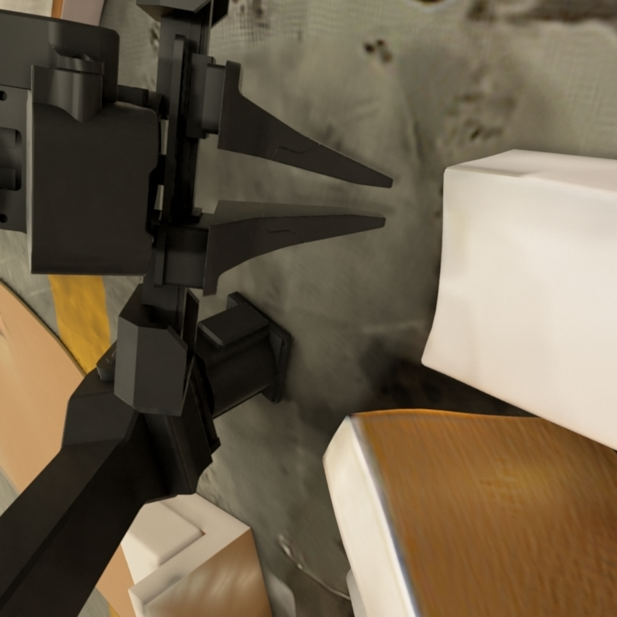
The 3D distance between the point at (30, 5) and the point at (552, 453) comes to 17 in.
Straight-line distance, the point at (473, 322) to the point at (177, 204): 5 in.
The depth of the point at (330, 224) is 9 in.
The z-distance from the camera to the point at (536, 369) is 9 in.
Of the point at (204, 604) and the point at (177, 204), the camera is closer to the point at (177, 204).
The segment joining the point at (536, 369) and the point at (204, 604) has a length of 17 in.
From where the picture was taken, the point at (30, 5) is about 16 in away.
